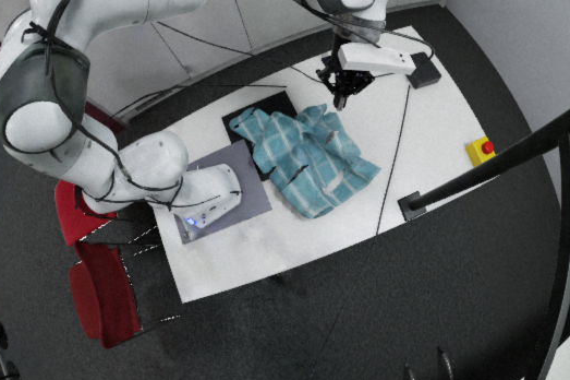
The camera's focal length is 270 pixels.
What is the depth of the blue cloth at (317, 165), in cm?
78.1
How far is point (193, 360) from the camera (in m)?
1.546
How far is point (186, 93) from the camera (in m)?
1.818
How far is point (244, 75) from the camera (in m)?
1.738
